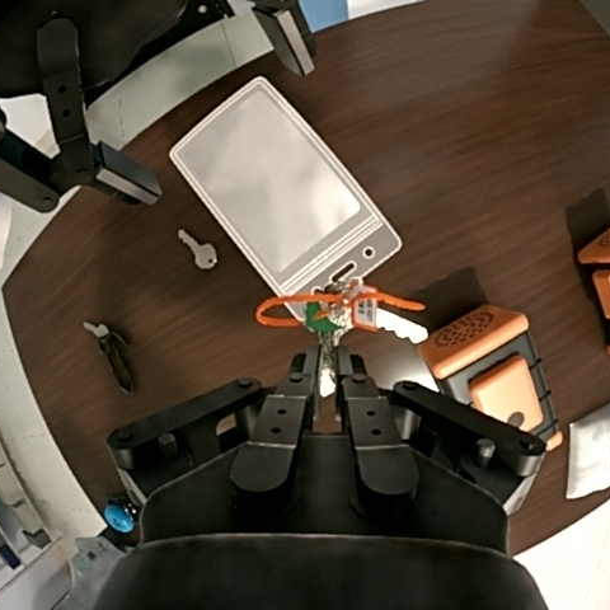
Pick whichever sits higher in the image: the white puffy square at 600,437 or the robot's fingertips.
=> the robot's fingertips
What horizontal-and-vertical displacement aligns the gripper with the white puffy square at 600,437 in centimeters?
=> right by 31.0 cm; down by 13.7 cm
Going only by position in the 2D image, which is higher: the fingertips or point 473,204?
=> point 473,204
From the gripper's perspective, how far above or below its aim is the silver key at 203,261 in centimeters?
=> up by 4.0 cm
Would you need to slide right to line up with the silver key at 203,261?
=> no
